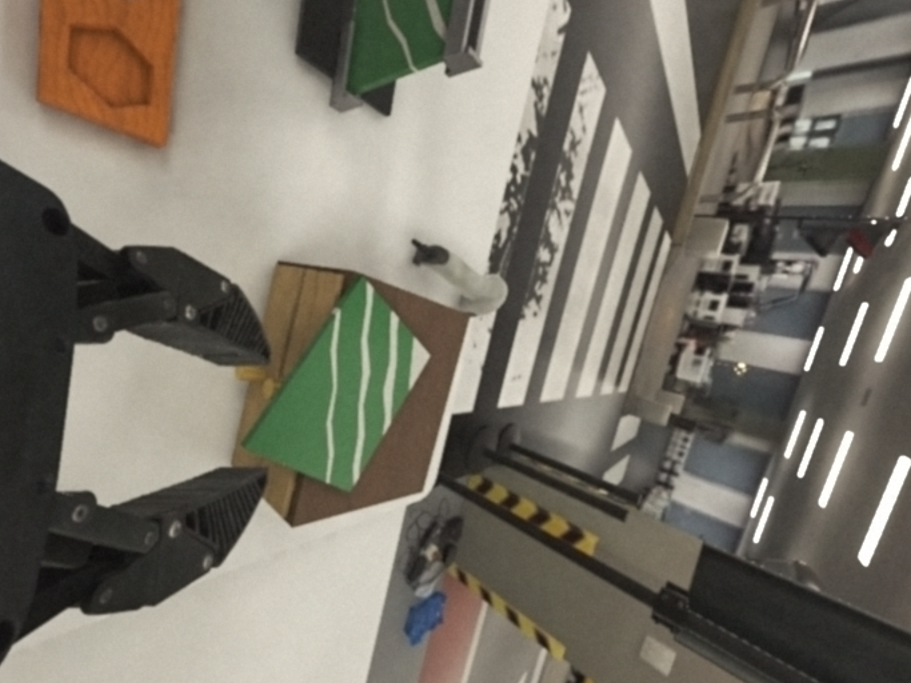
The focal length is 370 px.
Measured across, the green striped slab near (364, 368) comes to 14.9 cm.
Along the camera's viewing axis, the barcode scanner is 48.9 cm out.
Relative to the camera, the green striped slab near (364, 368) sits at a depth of 30.8 cm.
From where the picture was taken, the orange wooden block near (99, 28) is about 23.1 cm away.
